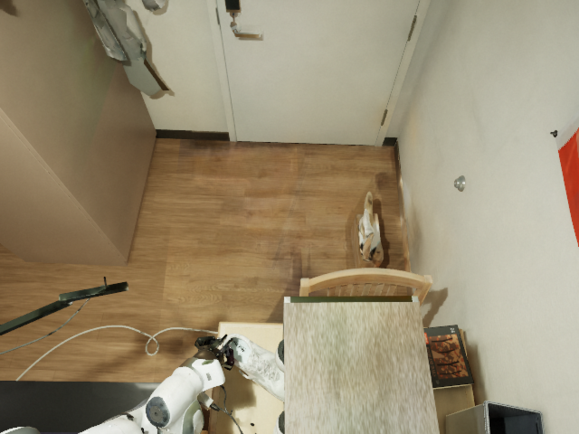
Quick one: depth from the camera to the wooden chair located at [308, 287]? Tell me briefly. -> Somewhere near 1.53 m.
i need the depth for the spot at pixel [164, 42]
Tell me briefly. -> 2.20 m or so.
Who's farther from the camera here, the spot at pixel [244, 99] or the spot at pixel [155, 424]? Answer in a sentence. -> The spot at pixel [244, 99] is the more distant one.
